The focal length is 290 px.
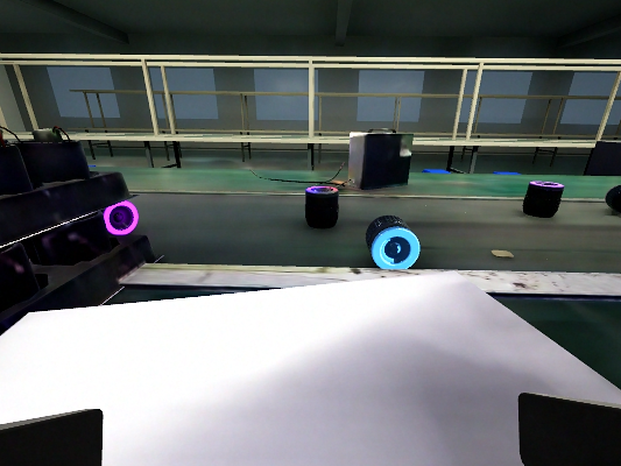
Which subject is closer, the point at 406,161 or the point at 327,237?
the point at 327,237

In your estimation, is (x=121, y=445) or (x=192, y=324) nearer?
(x=121, y=445)

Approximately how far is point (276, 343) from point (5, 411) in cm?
12.7

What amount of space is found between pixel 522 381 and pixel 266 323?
15.1 cm

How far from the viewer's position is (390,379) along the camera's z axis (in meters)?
0.15

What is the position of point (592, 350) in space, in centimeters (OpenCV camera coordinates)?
(22.9, 9.5, 22.3)

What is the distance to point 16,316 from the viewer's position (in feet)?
0.71

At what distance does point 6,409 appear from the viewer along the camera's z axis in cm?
13.9

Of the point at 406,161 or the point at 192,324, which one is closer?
the point at 192,324

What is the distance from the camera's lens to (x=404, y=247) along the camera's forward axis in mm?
345

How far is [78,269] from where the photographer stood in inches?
11.05

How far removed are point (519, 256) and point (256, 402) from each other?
1.347 feet

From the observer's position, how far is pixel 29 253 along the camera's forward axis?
1.036 feet

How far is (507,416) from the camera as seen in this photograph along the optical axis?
5.10 inches

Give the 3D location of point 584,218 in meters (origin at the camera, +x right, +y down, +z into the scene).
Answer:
(0.555, -0.029, 0.557)

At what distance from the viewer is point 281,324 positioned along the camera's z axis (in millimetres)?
193

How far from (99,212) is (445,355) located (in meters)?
0.36
